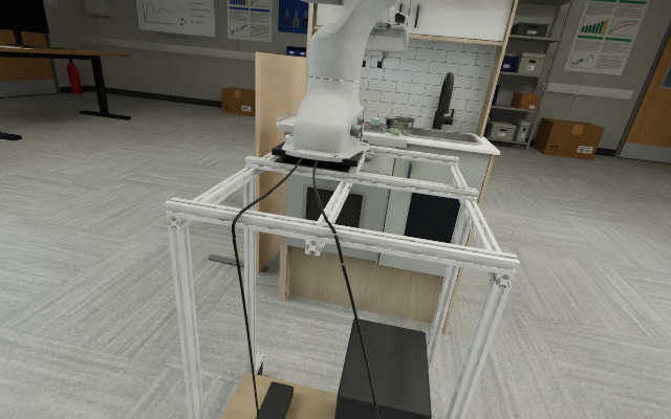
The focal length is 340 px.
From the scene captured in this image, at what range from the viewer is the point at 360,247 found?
43.9cm

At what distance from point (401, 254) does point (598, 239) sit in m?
2.341

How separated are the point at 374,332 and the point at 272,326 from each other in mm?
584

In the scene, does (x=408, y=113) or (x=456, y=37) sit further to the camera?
(x=408, y=113)

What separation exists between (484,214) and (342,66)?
6.587 ft

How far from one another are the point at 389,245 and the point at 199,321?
0.996 meters

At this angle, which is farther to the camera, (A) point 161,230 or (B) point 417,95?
(A) point 161,230

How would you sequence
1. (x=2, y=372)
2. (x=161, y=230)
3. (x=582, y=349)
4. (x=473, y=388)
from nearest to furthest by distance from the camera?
(x=473, y=388)
(x=2, y=372)
(x=582, y=349)
(x=161, y=230)

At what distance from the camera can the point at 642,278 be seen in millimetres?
1764

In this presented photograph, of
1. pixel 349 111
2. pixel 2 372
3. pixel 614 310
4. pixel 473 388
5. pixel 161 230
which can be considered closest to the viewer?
pixel 473 388

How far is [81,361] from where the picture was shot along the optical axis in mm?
1005

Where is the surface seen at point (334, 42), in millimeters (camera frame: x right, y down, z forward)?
(-1, -321, 662)

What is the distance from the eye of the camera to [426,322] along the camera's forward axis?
1.303m

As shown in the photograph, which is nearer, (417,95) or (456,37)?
(456,37)

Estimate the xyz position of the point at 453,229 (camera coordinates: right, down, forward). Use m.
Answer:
(0.374, 0.065, 1.092)

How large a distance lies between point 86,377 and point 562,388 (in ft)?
4.632

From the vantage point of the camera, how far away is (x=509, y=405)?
3.287ft

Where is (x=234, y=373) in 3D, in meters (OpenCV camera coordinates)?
(-0.299, 0.484, 1.017)

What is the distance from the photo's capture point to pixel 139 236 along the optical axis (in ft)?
5.534

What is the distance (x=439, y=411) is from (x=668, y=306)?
1345 millimetres

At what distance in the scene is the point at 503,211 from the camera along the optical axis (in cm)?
247.2

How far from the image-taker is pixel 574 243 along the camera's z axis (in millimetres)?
2074

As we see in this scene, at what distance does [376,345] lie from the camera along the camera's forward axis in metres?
0.701
